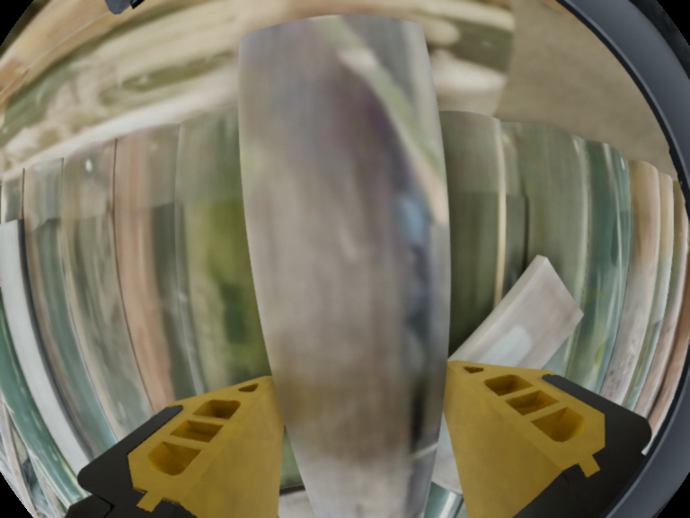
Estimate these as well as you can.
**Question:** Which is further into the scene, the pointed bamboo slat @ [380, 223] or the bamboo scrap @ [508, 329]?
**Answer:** The bamboo scrap

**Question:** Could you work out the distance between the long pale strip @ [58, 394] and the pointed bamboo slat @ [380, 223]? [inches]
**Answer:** 9.0 inches

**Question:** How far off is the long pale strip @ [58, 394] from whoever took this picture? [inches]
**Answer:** 4.0 inches

